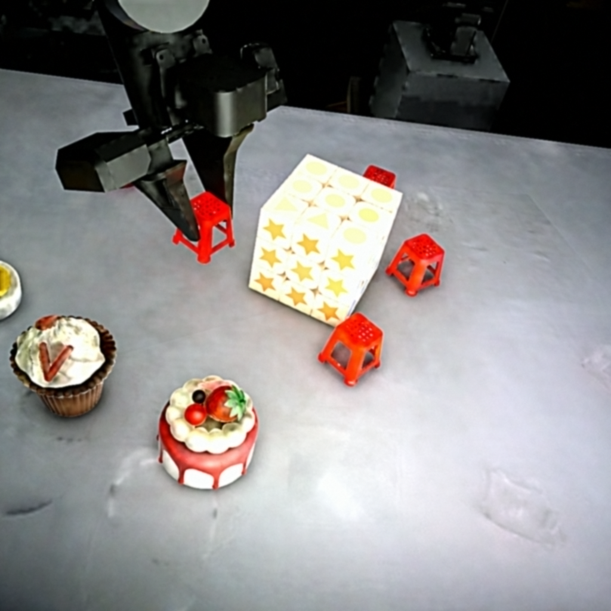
depth reading for the cupcake at (56, 377) ... 448 mm
point (502, 203) → the red toy stool at (211, 201) length ... 343 mm
dist the puzzle cube at (330, 247) to the cupcake at (56, 377) ... 217 mm
more distant of point (136, 114) / point (469, 157) ... point (469, 157)
point (502, 203) distance from viewpoint ... 753 mm
point (322, 169) minus point (579, 545) depth ... 96 mm
